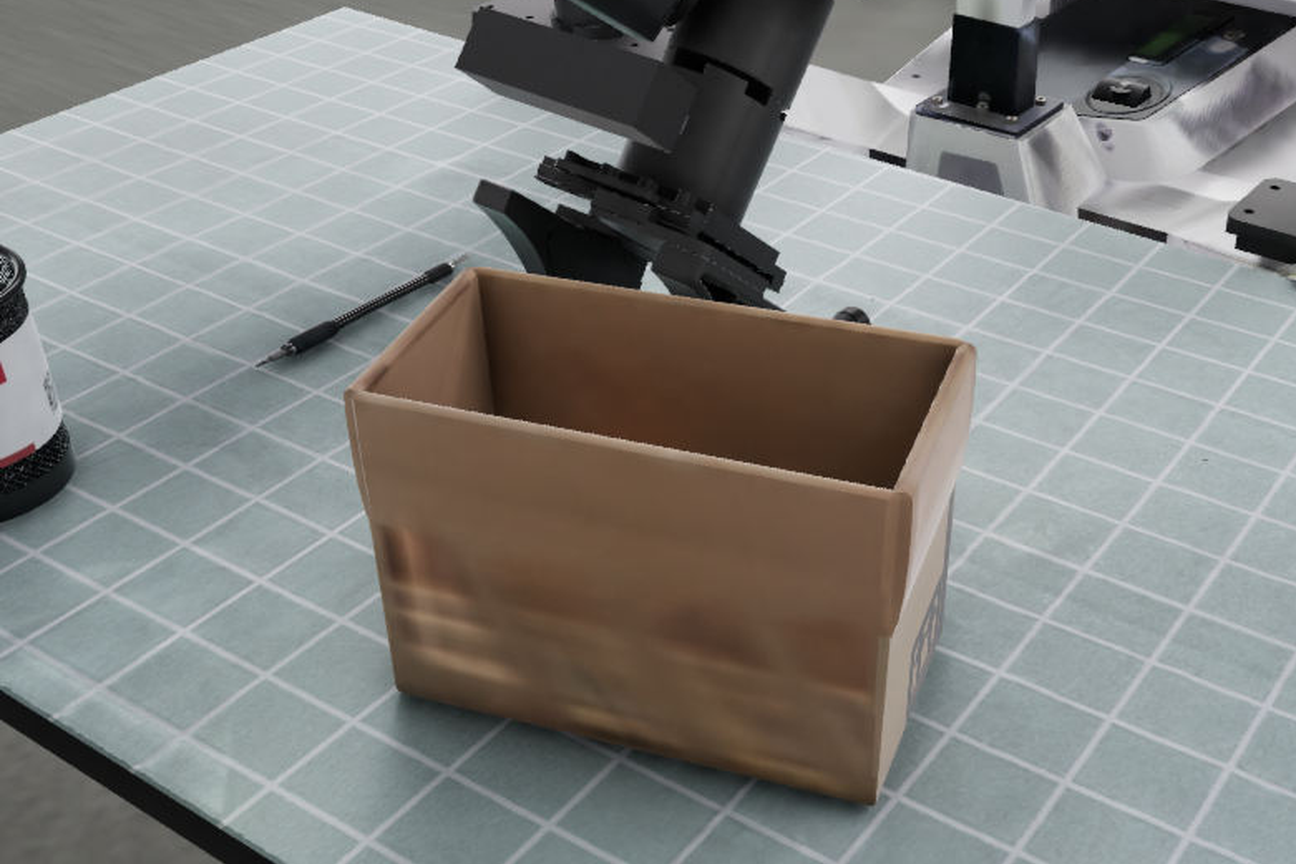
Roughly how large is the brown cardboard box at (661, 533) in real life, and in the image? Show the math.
Actual span ≈ 20.5 cm
Endpoints: (358, 488), (947, 576)
Span in pixels = √((947 - 358)² + (576 - 488)²) = 596 px
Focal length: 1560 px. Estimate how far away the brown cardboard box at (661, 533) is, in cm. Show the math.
Distance = focal length · actual span / span in pixels = 1560 · 20.5 / 596 = 53.7 cm
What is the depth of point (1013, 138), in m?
1.011
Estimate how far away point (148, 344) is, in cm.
79.3
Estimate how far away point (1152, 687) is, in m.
0.598
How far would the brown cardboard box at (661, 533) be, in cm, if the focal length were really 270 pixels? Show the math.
Distance = focal length · actual span / span in pixels = 270 · 20.5 / 596 = 9.3 cm
